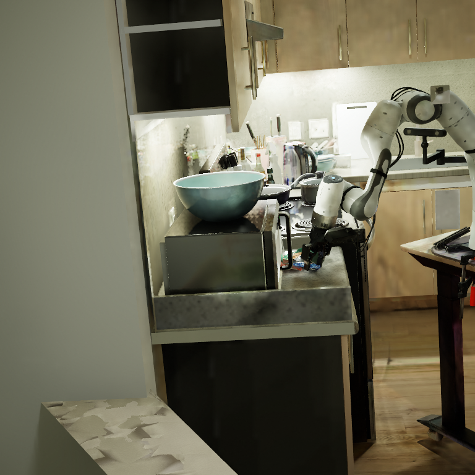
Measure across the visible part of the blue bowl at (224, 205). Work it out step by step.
Physical size ~ 25.4 cm
Opposite edges: (180, 200), (261, 193)
Apparent size = sqrt((261 - 180)**2 + (200 - 193)**2) = 81 px
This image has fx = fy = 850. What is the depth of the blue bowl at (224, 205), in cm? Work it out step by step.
Distance from the camera = focal length * physical size / apparent size = 850 * 25.4 / 81 = 266.5 cm
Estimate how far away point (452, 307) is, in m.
3.24
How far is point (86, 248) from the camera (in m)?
2.36
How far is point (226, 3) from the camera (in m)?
2.31
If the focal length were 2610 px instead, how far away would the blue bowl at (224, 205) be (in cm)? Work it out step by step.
Distance from the camera = focal length * physical size / apparent size = 2610 * 25.4 / 81 = 818.4 cm
